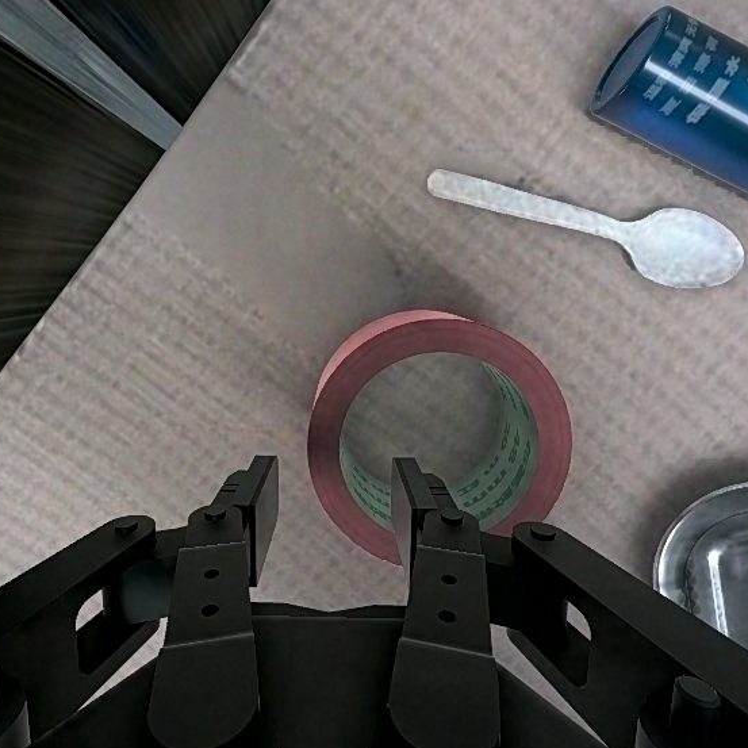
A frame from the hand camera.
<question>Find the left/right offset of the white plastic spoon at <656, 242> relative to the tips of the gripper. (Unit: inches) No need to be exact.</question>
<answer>Right 6 in.</answer>
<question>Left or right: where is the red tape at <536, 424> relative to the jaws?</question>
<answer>Right.</answer>
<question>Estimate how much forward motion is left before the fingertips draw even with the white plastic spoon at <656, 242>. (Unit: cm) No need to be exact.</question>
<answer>8 cm.</answer>
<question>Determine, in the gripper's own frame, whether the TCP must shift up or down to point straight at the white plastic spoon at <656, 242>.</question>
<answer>Up.</answer>
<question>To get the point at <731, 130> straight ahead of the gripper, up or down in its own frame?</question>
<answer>Up.</answer>
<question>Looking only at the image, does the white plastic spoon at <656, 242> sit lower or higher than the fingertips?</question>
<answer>Higher.</answer>
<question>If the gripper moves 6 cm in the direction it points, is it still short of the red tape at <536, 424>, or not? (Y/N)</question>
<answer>N.</answer>
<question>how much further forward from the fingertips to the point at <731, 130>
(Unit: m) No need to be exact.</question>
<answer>0.05 m.</answer>
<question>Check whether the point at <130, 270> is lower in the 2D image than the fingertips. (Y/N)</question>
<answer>N.</answer>
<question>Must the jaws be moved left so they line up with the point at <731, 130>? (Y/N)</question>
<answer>N.</answer>
